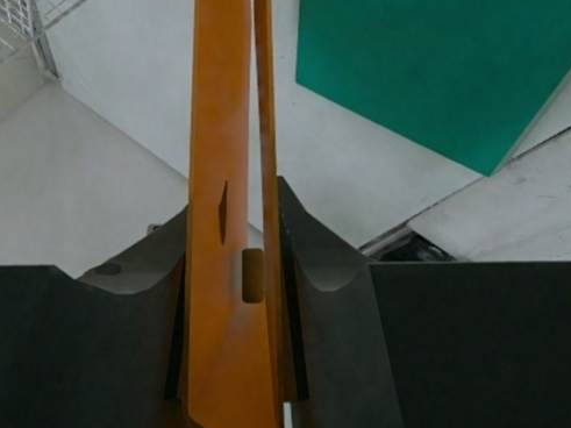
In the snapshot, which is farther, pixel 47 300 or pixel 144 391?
pixel 144 391

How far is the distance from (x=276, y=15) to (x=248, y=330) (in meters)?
0.382

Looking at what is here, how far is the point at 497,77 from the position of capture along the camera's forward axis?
36.8cm

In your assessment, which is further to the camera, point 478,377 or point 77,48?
point 77,48

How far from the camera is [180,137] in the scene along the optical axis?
32.76 inches

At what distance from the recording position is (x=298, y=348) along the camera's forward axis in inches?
3.16

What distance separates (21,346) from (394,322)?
0.081 ft

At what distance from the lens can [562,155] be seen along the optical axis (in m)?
0.421

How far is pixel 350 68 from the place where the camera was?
450mm

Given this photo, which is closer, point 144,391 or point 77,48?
point 144,391

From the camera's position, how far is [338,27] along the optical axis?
415 millimetres

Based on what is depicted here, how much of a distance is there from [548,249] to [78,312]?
1.943 ft

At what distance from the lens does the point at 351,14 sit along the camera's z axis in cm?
39.4

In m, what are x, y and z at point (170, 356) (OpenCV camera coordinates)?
(-0.019, 0.022, 0.078)

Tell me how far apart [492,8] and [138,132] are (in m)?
0.762

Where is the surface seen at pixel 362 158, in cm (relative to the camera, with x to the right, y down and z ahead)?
(9.7, -7.9, 58.5)

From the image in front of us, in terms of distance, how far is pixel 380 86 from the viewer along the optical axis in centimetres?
44.8
